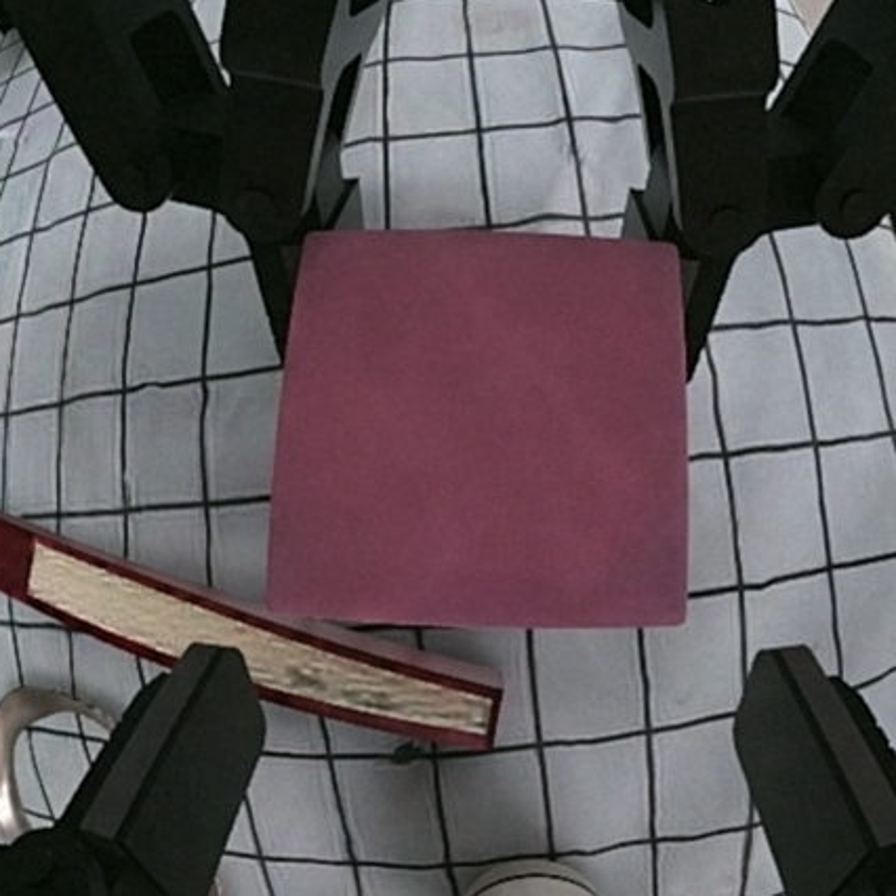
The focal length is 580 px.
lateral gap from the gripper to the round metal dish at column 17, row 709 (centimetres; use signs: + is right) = -22
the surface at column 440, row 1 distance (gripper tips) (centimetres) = 30
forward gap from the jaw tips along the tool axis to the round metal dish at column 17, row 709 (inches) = 2
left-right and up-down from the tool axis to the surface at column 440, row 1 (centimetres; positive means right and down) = (-3, -18)
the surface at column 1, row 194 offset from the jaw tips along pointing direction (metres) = 0.19
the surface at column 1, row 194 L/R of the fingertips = left
